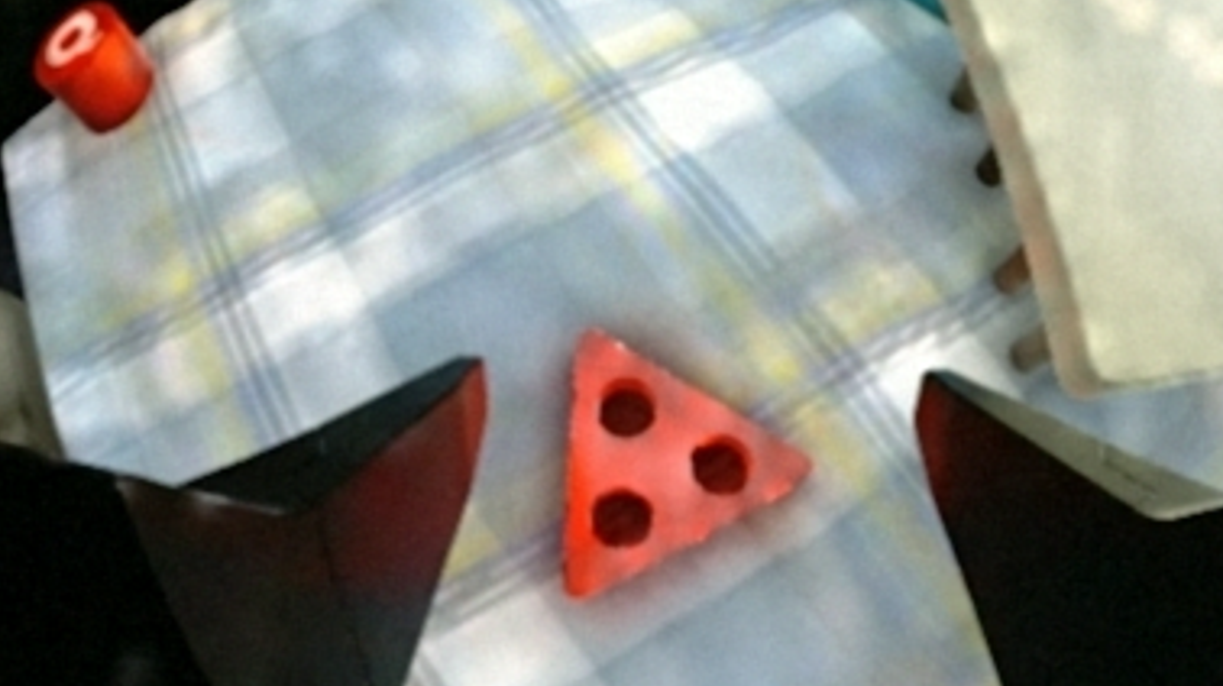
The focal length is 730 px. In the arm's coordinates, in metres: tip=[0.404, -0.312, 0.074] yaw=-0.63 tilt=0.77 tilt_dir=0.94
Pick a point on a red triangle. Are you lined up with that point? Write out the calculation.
Red triangle: at (664, 480)
Spot straight below the gripper: (692, 433)
Offset right in the image ~ -0.004 m
Offset up in the image ~ -0.009 m
Image right, in the arm's axes = (cos(yaw), sin(yaw)) = (cos(-0.63), sin(-0.63)) = (0.808, -0.589)
Image up, in the arm's axes = (-sin(yaw), cos(yaw)) = (0.589, 0.808)
Move = offset right * image right + offset up * image up = -0.004 * (0.808, -0.589) + (-0.009) * (0.589, 0.808) = (-0.009, -0.005) m
New position = tip + move = (0.404, -0.312) + (-0.009, -0.005) = (0.395, -0.317) m
Length of the move = sqrt((-0.009)**2 + (-0.005)**2) = 0.010 m
Lined up (within 0.02 m)? 0.010 < 0.02, so yes
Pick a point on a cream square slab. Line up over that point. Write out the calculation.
Cream square slab: at (1130, 121)
Spot straight below the gripper: (692, 433)
Offset right in the image ~ 0.087 m
Offset up in the image ~ 0.052 m
Image right, in the arm's axes = (cos(yaw), sin(yaw)) = (cos(-0.63), sin(-0.63)) = (0.808, -0.589)
Image up, in the arm's axes = (-sin(yaw), cos(yaw)) = (0.589, 0.808)
Move = offset right * image right + offset up * image up = 0.087 * (0.808, -0.589) + 0.052 * (0.589, 0.808) = (0.101, -0.009) m
New position = tip + move = (0.404, -0.312) + (0.101, -0.009) = (0.505, -0.321) m
Length of the move = sqrt(0.101**2 + (-0.009)**2) = 0.101 m
Lined up before moving (within 0.02 m)? 0.101 >= 0.02, so no
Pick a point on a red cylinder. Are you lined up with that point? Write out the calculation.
Red cylinder: at (82, 59)
Spot straight below the gripper: (692, 433)
Offset right in the image ~ -0.169 m
Offset up in the image ~ 0.084 m
Image right, in the arm's axes = (cos(yaw), sin(yaw)) = (cos(-0.63), sin(-0.63)) = (0.808, -0.589)
Image up, in the arm's axes = (-sin(yaw), cos(yaw)) = (0.589, 0.808)
Move = offset right * image right + offset up * image up = -0.169 * (0.808, -0.589) + 0.084 * (0.589, 0.808) = (-0.087, 0.167) m
New position = tip + move = (0.404, -0.312) + (-0.087, 0.167) = (0.317, -0.145) m
Length of the move = sqrt((-0.087)**2 + 0.167**2) = 0.188 m
Lined up (within 0.02 m)? 0.188 >= 0.02, so no
